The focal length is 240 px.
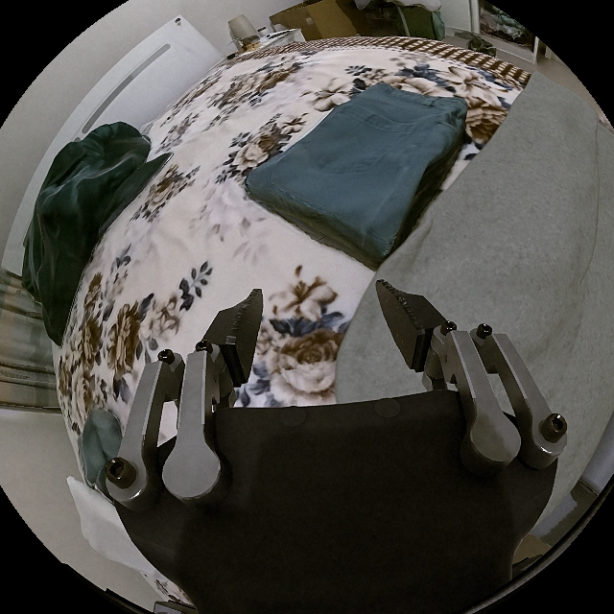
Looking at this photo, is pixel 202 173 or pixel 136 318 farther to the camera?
pixel 202 173

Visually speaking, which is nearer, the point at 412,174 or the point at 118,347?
the point at 412,174

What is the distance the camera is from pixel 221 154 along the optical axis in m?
0.454

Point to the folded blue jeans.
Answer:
(394, 134)

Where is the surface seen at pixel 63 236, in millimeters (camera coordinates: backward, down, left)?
(-517, -242, 836)

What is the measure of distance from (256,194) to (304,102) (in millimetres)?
284

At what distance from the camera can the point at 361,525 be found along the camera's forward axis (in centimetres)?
2.6

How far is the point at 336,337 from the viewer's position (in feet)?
0.885

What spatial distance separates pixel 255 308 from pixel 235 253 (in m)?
0.266

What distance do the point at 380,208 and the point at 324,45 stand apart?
85.1cm

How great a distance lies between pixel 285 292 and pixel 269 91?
60.8 cm

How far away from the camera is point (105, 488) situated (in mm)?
255

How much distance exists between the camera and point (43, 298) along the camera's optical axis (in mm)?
564

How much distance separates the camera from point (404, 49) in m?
0.345

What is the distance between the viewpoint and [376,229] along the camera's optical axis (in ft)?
0.770

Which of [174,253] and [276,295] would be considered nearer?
[276,295]

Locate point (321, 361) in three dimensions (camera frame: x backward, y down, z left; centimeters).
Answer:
(-26.9, 6.1, -1.7)

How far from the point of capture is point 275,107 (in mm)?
437
